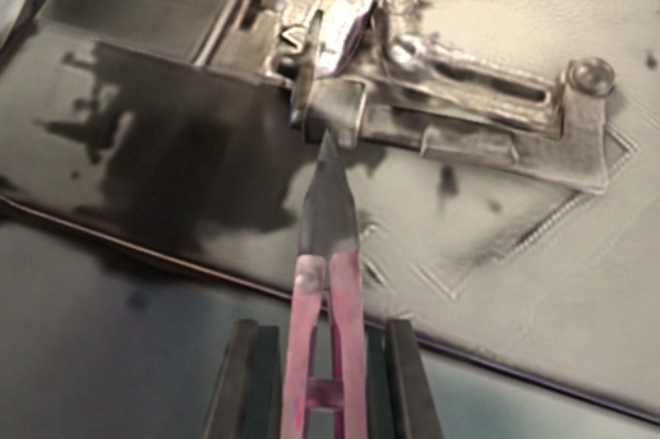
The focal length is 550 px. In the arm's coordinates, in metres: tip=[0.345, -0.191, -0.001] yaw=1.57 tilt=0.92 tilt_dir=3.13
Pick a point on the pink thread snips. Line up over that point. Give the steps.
Pink thread snips: at (336, 275)
Spot straight below the gripper: (322, 388)
Gap right in the image ≈ 0.003 m
Gap up in the image ≈ 0.018 m
Image right, in the arm's axes = (cos(yaw), sin(yaw)) = (cos(1.57), sin(1.57)) = (0.001, 1.000)
Image up, in the arm's axes = (-sin(yaw), cos(yaw)) = (-1.000, 0.001)
Move = gap right × image right + gap up × image up = 0.003 × (0.001, 1.000) + 0.018 × (-1.000, 0.001) = (-0.018, 0.003) m
Target = tip + move = (0.345, -0.191) + (-0.018, 0.003) = (0.327, -0.188) m
Distance to move = √((-0.018)² + 0.003²) = 0.018 m
Lined up before moving (within 0.02 m)? 0.018 < 0.02, so yes
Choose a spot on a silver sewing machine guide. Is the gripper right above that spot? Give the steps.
Silver sewing machine guide: at (350, 114)
Spot straight below the gripper: (322, 388)
Gap right in the image ≈ 0.007 m
Gap up in the image ≈ 0.064 m
Image right, in the arm's axes = (cos(yaw), sin(yaw)) = (cos(1.57), sin(1.57)) = (0.001, 1.000)
Image up, in the arm's axes = (-sin(yaw), cos(yaw)) = (-1.000, 0.001)
Move = gap right × image right + gap up × image up = 0.007 × (0.001, 1.000) + 0.064 × (-1.000, 0.001) = (-0.064, 0.007) m
Target = tip + move = (0.345, -0.191) + (-0.064, 0.007) = (0.281, -0.184) m
Distance to move = √((-0.064)² + 0.007²) = 0.064 m
Lined up (within 0.02 m)? 0.064 ≥ 0.02, so no
